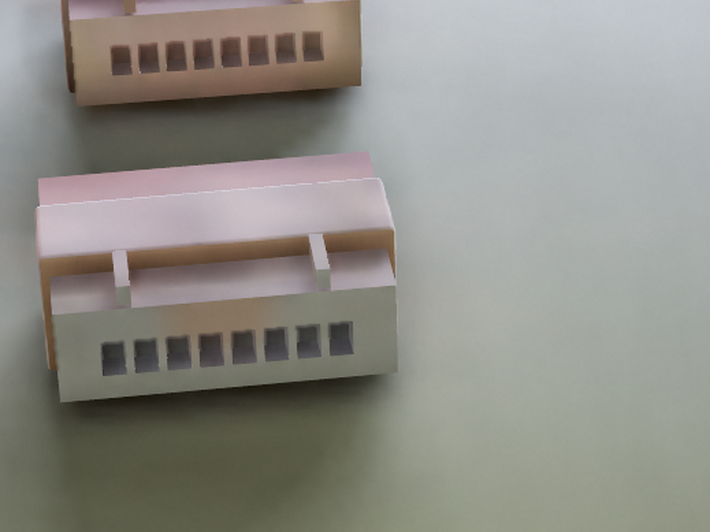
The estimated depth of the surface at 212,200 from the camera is 0.257 m.
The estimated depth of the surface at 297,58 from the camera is 0.297 m.
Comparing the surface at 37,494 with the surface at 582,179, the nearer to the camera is the surface at 37,494.
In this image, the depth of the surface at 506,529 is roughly 0.237 m.
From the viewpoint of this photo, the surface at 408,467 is 0.245 m away.
